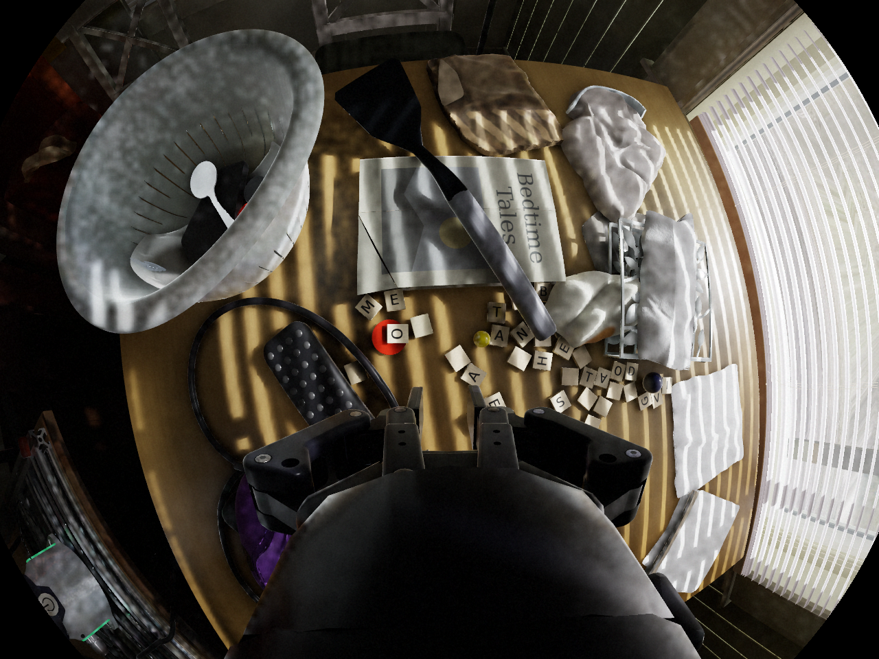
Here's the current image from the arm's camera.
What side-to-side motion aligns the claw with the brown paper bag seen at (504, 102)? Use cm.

Right by 7.7cm

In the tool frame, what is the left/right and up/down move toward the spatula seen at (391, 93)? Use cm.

Left by 5.4cm, up by 27.1cm

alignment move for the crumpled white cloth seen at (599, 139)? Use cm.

Right by 19.4cm, up by 25.4cm

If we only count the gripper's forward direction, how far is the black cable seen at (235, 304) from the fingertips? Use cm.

Approx. 12.2cm

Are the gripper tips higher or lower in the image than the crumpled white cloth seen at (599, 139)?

Lower

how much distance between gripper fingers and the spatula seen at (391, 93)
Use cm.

Approx. 30.9cm

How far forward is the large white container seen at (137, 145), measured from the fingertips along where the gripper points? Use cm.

Approx. 4.3cm

